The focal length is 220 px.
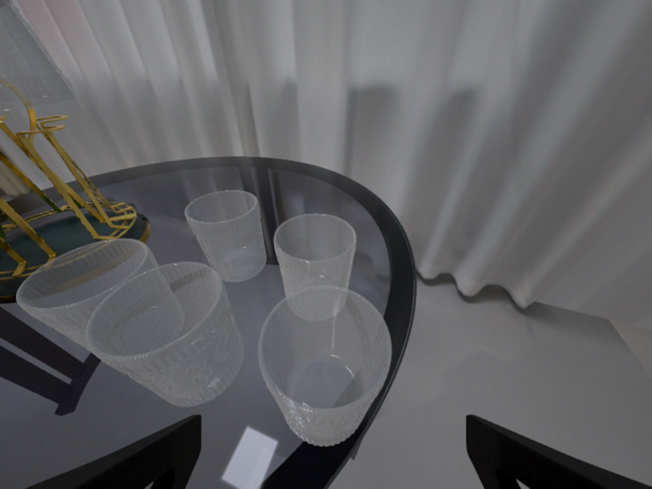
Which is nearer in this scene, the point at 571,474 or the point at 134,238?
the point at 571,474

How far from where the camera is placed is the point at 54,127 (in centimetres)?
23.5

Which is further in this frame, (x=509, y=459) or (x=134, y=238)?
(x=134, y=238)

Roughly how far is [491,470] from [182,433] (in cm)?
9.9

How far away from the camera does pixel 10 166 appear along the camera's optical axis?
0.300m

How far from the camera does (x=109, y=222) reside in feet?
1.061

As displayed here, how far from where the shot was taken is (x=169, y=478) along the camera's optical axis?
68 mm

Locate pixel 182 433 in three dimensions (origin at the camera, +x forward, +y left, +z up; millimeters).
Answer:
(72, 46, -61)

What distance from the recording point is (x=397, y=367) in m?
0.211

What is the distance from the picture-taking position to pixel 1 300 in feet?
0.843

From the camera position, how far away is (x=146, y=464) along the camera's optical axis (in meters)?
0.058

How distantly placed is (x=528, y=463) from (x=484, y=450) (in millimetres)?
19

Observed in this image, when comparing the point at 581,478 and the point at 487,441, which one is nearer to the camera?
the point at 581,478

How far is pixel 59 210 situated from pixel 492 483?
1.875 feet

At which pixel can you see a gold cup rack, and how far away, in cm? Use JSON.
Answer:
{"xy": [21, 223], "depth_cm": 24.6}

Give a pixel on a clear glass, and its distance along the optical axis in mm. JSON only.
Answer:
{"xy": [343, 344], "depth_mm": 197}

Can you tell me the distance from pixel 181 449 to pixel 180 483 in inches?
0.41

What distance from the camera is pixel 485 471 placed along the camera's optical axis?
0.239ft

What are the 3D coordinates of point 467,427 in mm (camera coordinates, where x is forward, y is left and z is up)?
(82, -52, -67)
